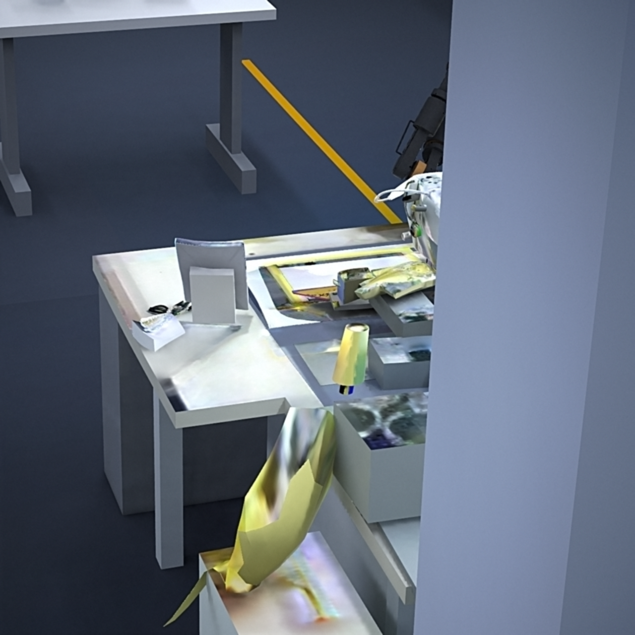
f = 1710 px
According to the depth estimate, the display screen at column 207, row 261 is 3.88 m from the camera.
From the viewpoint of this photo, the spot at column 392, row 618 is 3.30 m away.
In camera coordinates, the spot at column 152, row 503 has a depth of 4.73 m.
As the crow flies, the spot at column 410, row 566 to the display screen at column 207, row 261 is 1.04 m.
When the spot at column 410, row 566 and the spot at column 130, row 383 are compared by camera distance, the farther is the spot at column 130, row 383.
